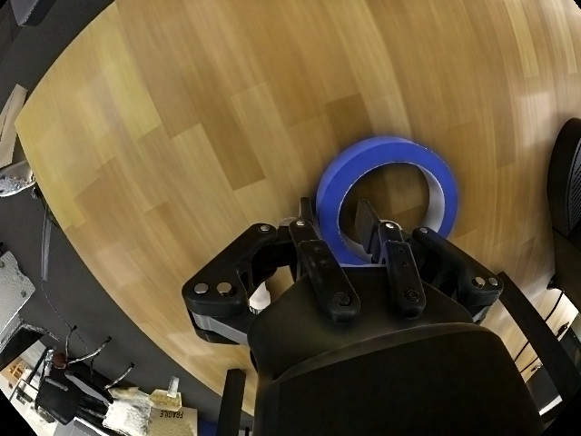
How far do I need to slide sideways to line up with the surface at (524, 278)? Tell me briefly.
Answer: Something like 28.2 cm right.
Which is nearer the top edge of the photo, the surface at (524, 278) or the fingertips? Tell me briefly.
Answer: The fingertips are closer to the top edge than the surface at (524, 278).
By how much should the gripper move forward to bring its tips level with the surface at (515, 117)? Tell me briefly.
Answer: 0.5 cm along the approach axis.
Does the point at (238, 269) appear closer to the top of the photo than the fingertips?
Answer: No.
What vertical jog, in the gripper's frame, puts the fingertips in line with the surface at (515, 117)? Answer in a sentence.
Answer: You need 8.7 cm up.
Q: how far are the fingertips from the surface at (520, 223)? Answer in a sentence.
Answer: That's about 21.3 cm.
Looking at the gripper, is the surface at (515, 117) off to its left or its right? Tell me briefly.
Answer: Going by the photo, right.
